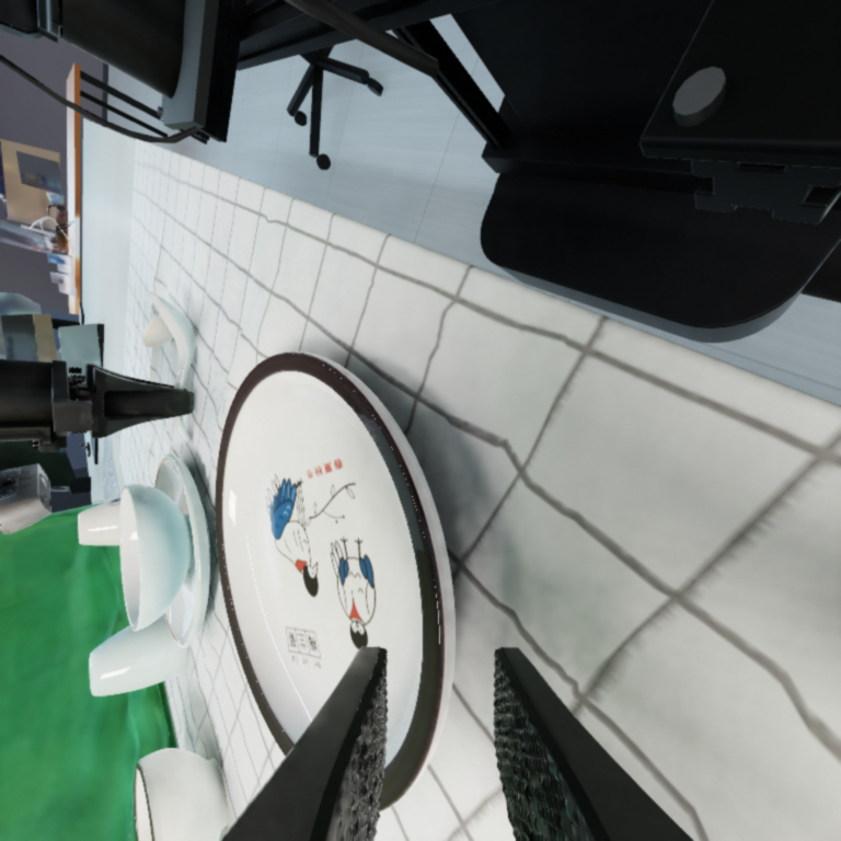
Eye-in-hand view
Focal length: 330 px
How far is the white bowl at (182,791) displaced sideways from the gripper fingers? Left 191 mm
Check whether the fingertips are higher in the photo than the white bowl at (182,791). Yes
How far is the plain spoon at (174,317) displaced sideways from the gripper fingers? Left 222 mm
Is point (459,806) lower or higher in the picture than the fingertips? Lower
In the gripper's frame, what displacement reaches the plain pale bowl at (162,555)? Left 213 mm / down 54 mm / forward 190 mm
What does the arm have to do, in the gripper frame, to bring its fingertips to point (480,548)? Right 15 mm / up 19 mm / forward 34 mm
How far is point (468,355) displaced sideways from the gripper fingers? Right 11 mm
